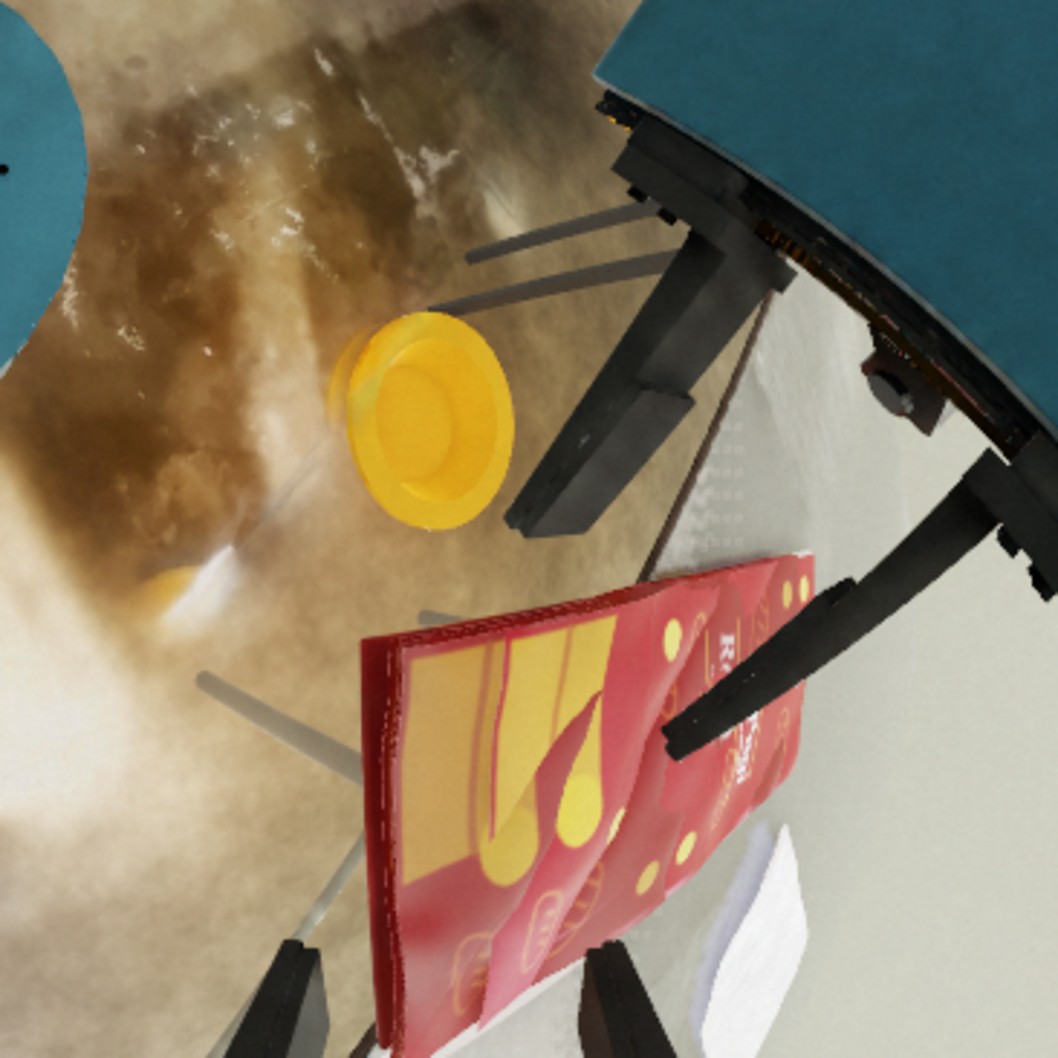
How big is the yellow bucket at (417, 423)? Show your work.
Real span ≈ 39.4 cm
Edge pixels: (430, 312), (430, 529)
Span in the image = 529 - 312 = 217 px
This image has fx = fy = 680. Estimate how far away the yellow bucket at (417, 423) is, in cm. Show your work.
Distance from the camera = focal length * real span / span in the image = 680 * 39.4 / 217 = 123.5 cm
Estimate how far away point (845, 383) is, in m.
0.375
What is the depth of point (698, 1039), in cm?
29.2
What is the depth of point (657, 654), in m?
0.178
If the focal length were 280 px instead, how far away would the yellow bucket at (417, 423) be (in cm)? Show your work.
Distance from the camera = focal length * real span / span in the image = 280 * 39.4 / 217 = 50.8 cm
